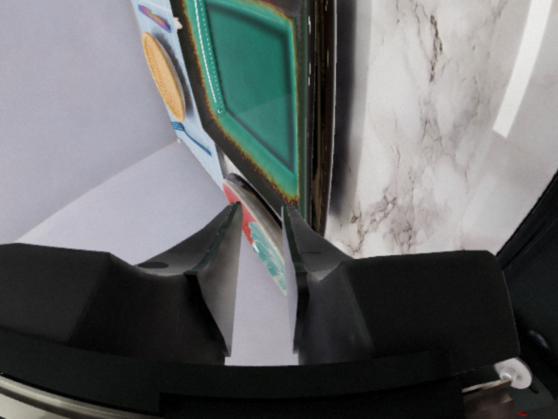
Q: nearer the camera? pixel [340, 42] or the green square plate located at [233, 64]
A: pixel [340, 42]
Q: For pixel [550, 387] and pixel [545, 36], how much farther from the camera is the first, in cm? Digits only.
A: 4.0
Q: What's the 3D distance pixel [340, 42] to the green square plate located at [233, 64], in cm? Digits only.
A: 12.1
